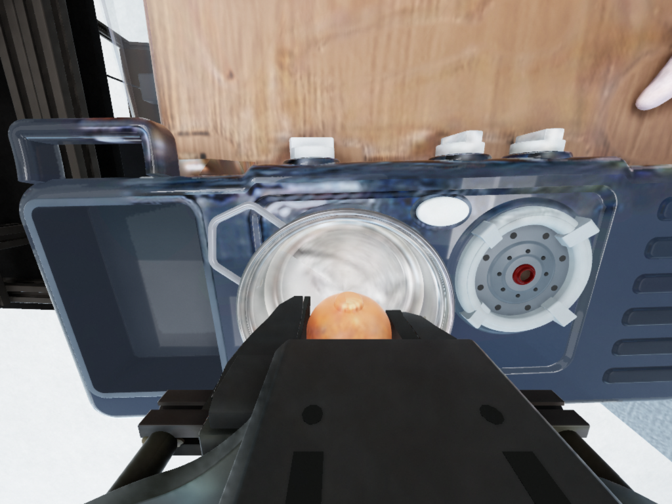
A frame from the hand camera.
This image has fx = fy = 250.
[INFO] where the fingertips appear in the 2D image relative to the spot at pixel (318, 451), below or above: Above
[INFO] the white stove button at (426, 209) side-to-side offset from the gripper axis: Right by 47 mm
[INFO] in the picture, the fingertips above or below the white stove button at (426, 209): Below
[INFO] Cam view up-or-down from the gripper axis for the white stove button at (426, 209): Up
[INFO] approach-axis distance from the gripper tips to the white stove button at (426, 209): 50 mm
